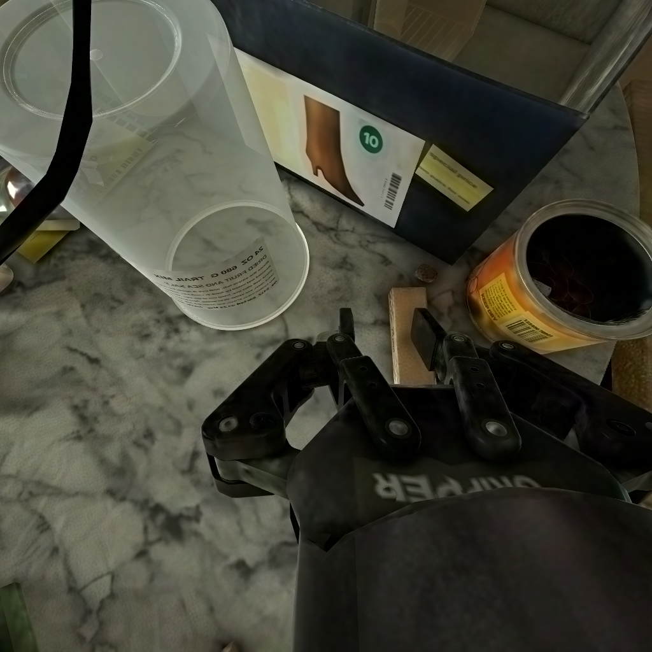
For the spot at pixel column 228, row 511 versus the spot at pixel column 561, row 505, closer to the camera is the spot at pixel column 561, row 505.
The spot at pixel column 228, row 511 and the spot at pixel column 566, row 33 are 53.6 centimetres apart.
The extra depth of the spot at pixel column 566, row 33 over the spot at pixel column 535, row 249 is 7.8 centimetres.
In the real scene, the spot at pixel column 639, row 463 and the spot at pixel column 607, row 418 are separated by 1.2 centimetres, point to point.
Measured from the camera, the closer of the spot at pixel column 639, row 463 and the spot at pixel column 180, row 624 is the spot at pixel column 639, row 463.
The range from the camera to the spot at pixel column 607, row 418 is 7.7 centimetres.
